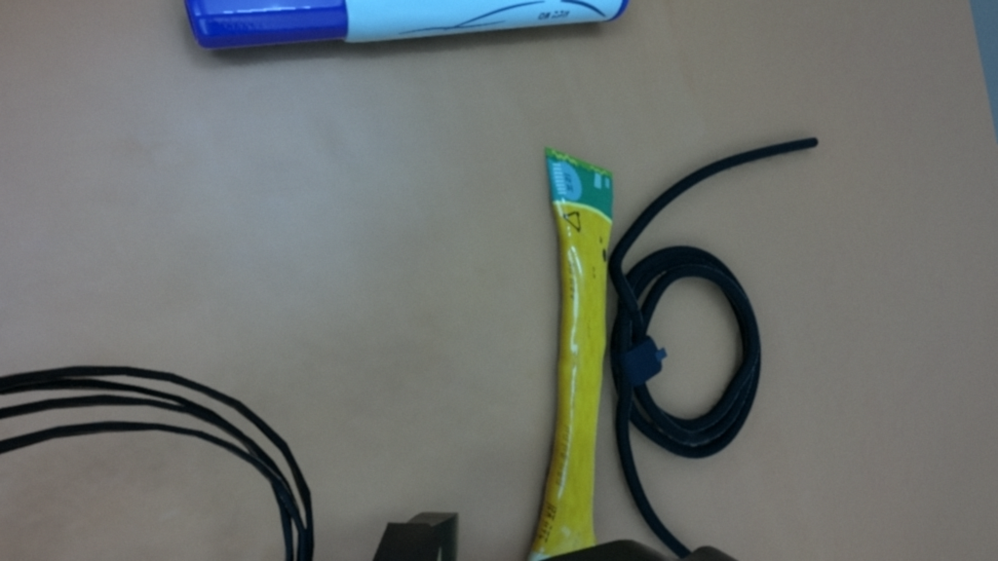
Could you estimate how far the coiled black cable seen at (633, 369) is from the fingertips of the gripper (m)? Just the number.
0.072
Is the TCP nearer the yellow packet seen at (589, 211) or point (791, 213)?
yellow packet seen at (589, 211)
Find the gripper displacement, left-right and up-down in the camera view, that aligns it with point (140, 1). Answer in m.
left 0.093 and up 0.129
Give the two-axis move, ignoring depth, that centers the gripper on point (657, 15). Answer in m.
right 0.057 and up 0.159
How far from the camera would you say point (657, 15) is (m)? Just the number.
0.211
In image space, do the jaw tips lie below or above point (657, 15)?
below
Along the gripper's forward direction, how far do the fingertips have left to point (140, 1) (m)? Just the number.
0.007
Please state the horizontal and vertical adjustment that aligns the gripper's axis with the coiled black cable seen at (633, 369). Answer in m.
right 0.041 and up 0.027
